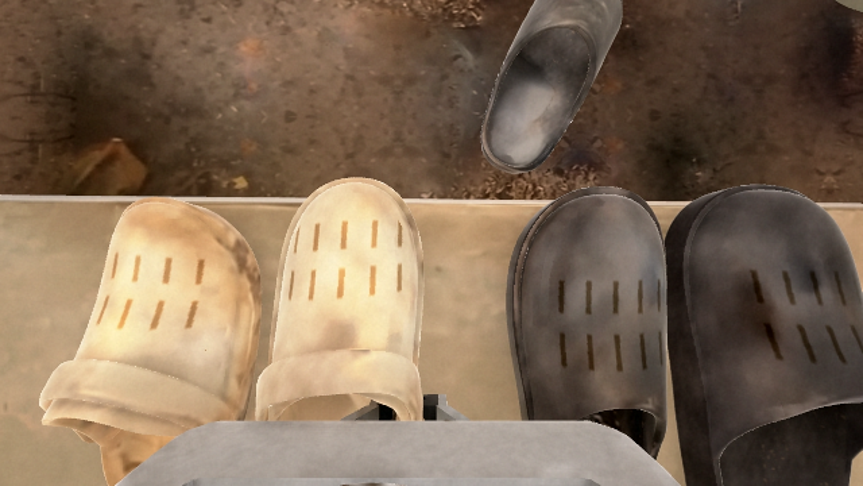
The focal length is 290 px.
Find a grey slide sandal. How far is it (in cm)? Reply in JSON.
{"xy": [529, 81], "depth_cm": 35.6}
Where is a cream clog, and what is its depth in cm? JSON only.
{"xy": [375, 326], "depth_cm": 15.4}
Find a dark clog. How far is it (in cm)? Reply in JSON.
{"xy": [561, 320], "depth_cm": 18.9}
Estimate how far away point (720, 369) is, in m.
0.198
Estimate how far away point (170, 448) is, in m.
0.118
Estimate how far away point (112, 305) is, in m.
0.175
